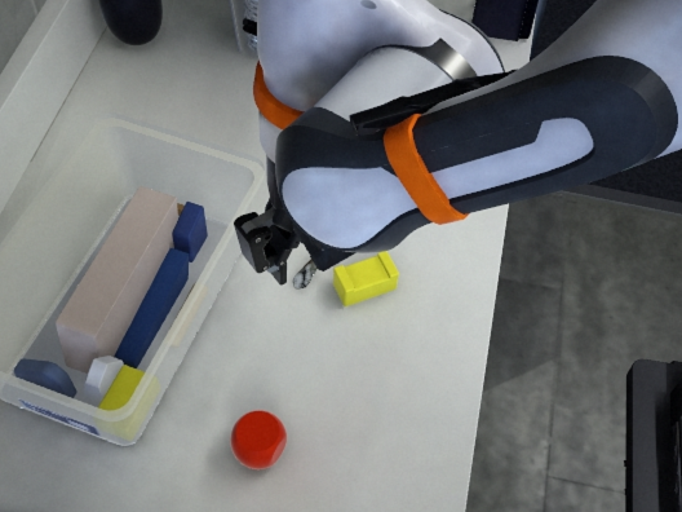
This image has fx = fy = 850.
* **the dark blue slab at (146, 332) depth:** 35.5 inches
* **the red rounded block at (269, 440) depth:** 32.2 inches
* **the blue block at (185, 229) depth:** 37.2 inches
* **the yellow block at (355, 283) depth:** 37.0 inches
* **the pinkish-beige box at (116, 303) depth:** 34.0 inches
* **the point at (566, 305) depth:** 80.5 inches
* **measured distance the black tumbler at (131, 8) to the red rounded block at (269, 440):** 24.1 inches
